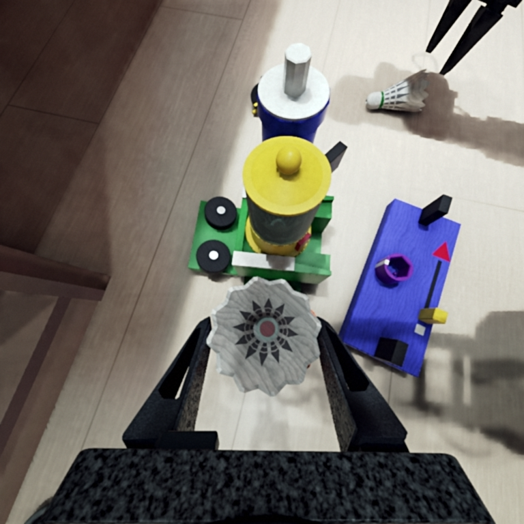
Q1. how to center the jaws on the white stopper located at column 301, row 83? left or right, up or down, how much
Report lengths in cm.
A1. Adjust 3.9cm right and 15.3cm up.

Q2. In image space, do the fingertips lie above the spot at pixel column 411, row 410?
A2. Yes.

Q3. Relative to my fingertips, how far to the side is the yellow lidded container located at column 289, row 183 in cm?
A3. Around 2.1cm right.

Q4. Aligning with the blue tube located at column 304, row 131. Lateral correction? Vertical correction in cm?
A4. 4.8cm right and 11.1cm up in the gripper frame.

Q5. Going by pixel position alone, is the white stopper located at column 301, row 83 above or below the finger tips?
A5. In the photo, the white stopper located at column 301, row 83 is above the finger tips.

